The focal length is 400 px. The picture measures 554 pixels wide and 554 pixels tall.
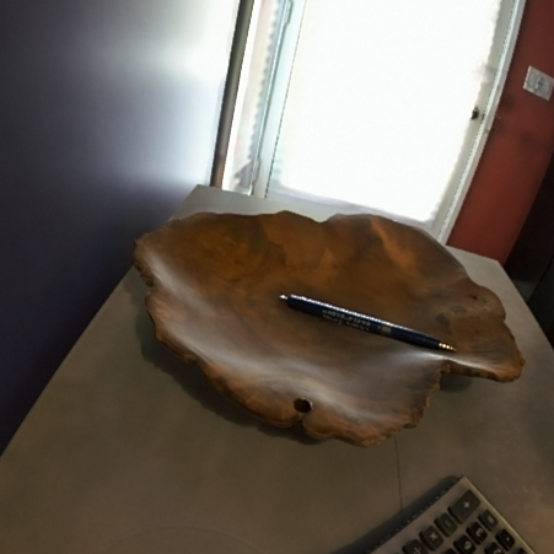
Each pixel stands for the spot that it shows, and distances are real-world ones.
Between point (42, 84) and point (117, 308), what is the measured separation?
6.74 inches

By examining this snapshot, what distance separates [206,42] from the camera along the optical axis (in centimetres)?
48.3

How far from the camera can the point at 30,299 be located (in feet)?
0.70

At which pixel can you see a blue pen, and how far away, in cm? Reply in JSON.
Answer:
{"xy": [292, 304], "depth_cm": 30.5}

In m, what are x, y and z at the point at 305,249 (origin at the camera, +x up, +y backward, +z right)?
(0.024, -0.349, 0.025)

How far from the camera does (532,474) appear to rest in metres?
0.22

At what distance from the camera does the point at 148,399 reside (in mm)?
223

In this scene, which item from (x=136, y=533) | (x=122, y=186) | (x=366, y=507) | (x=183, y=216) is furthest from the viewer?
(x=183, y=216)

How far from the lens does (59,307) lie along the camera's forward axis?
10.14 inches

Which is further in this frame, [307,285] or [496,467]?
[307,285]

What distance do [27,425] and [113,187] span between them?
20.8 cm

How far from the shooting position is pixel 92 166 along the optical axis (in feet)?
0.86

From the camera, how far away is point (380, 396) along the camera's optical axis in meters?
0.22

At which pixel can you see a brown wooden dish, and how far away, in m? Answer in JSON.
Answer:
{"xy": [219, 310], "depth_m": 0.279}

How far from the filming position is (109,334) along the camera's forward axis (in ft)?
0.85

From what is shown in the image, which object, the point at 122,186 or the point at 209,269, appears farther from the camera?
the point at 122,186

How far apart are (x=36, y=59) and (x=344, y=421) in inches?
9.46

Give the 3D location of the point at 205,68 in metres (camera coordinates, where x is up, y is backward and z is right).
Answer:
(0.307, -0.520, -0.100)

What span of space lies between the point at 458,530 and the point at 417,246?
0.902ft
